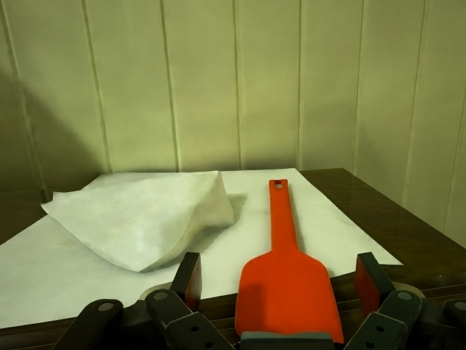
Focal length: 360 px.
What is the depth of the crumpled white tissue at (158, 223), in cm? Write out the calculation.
Actual span: about 13.4 cm
Opposite edges: (73, 235), (233, 213)
Span in the image = sqrt((233 - 73)^2 + (235 - 213)^2) = 162 px
Distance from the camera = focal length * actual span / span in the image = 360 * 13.4 / 162 = 29.8 cm
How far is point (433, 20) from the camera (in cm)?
48.2
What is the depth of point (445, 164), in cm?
55.8
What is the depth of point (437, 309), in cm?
13.6
